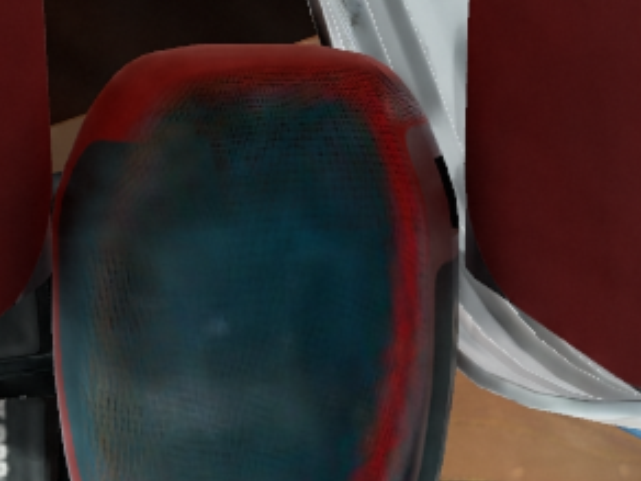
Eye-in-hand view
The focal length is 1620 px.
Question: Let me know the depth of the spot at pixel (587, 240).
Answer: About 11 centimetres.

Question: Could you estimate how far the spot at pixel (246, 82) is from the camera?
Answer: Its depth is about 12 centimetres.

Question: does the camera sit more than 30 centimetres from the spot at pixel (448, 216)
Return a boolean.
Answer: False

Question: How far into the scene is the spot at pixel (415, 172), counting from the camera?
Answer: It's about 12 centimetres away.

Question: what is distance of the spot at pixel (552, 240) to the camera
Answer: Approximately 12 centimetres.

Question: Which one is closer up, the spot at pixel (369, 282) or the spot at pixel (514, 442)?
Answer: Pretty sure it's the spot at pixel (369, 282).

